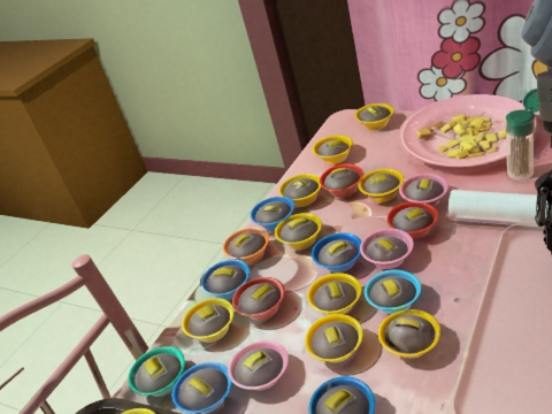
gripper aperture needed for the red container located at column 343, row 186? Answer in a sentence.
A grasp on the red container located at column 343, row 186 requires a jaw opening of about 7.0 cm.

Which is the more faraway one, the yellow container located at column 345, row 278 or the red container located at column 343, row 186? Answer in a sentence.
Between the red container located at column 343, row 186 and the yellow container located at column 345, row 278, the one that lies farther from the camera is the red container.

